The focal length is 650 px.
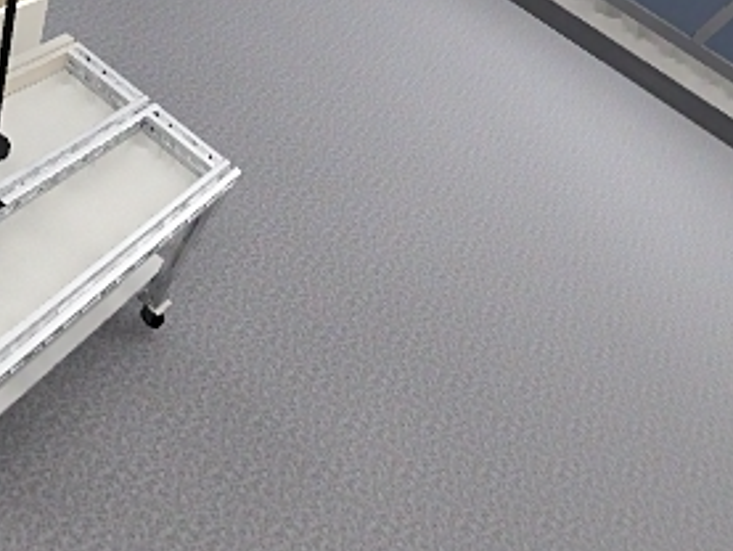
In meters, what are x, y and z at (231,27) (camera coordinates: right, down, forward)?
(-0.499, -0.890, 2.247)

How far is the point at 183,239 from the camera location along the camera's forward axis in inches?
47.14

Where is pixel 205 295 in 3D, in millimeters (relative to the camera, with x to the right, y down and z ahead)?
(-405, 45, 1536)

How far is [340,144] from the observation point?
2.168 metres

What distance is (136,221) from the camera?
956 millimetres

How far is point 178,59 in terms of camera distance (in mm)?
1995

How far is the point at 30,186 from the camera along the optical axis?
83.5 cm

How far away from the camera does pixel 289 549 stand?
51.73 inches

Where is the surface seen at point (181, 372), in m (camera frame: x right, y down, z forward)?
(-0.419, 0.211, 1.385)

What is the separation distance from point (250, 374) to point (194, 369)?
0.135 meters

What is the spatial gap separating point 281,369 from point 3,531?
2.331 ft

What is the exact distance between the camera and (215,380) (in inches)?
56.09

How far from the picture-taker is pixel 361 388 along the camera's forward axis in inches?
64.74

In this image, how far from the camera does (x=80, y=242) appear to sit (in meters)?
0.878
